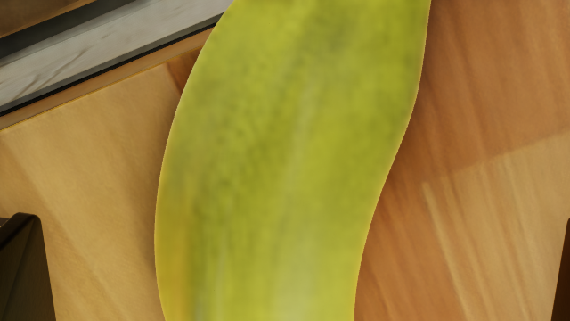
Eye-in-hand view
The distance between the camera and point (201, 167) comes out to 2.6 in.
The distance between the camera and point (224, 292) comes out to 2.7 in.
The distance between the camera and point (389, 94) comes out to 2.5 in.
The distance between the camera and point (442, 235) comes out to 4.1 in.
The distance between the camera and point (532, 128) comes out to 3.7 in.
The distance between the camera and point (140, 53) comes out to 3.9 in.
Seen from the camera, point (391, 50) lies at a depth of 2.5 in.
